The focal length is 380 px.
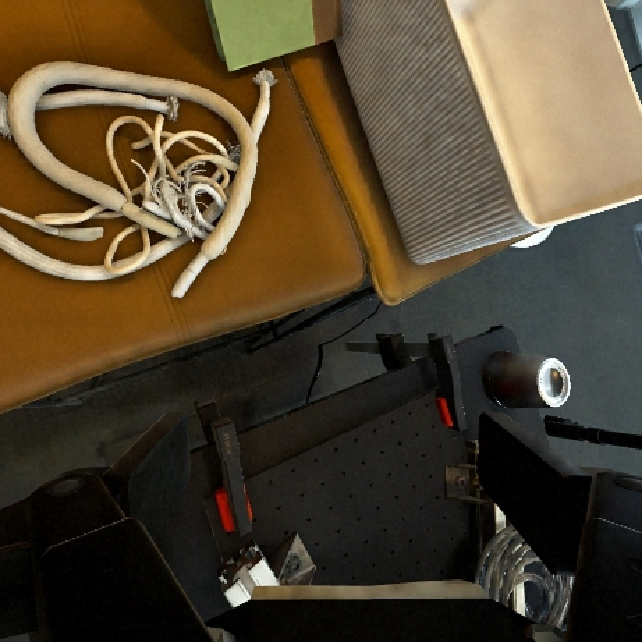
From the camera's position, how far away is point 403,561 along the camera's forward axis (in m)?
0.424

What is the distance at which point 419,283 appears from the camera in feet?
1.634

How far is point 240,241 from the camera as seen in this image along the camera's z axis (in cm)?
41.7

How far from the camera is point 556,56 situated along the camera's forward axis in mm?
511

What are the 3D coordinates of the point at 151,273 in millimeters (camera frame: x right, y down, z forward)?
(-178, -50, 384)

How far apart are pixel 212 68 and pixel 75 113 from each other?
0.155 m

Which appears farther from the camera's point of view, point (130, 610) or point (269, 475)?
point (269, 475)

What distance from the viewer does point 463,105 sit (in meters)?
0.341

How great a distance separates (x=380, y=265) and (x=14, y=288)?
14.55 inches

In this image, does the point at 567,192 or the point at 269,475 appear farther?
the point at 567,192

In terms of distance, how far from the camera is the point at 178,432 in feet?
0.334

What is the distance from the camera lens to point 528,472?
0.290 ft

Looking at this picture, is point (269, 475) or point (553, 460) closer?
point (553, 460)

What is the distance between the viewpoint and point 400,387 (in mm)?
457

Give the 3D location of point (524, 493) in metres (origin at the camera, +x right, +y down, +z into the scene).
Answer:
(0.046, 0.040, 0.090)

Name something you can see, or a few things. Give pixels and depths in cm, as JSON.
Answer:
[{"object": "frayed white cord", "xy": [170, 209], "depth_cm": 35.7}, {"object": "thick white rope", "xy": [117, 202], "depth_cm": 35.5}, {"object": "steel cup", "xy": [518, 371], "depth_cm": 46.5}]

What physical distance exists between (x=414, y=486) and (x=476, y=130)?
375 mm

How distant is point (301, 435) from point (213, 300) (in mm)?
172
